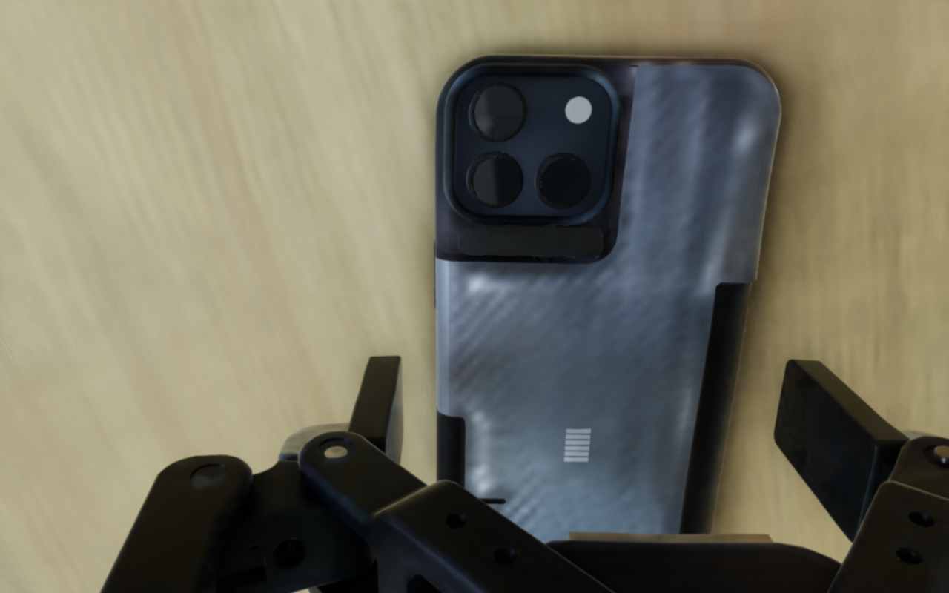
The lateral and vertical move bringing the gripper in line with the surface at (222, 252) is 9 centimetres to the left and 3 centimetres up.
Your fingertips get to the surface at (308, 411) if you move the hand 7 centimetres to the left, 1 centimetre down and 1 centimetre forward.
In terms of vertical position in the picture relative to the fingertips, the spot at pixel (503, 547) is further down.
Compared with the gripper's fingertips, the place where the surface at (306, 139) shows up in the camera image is higher.
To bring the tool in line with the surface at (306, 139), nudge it left.
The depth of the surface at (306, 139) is 16 centimetres.
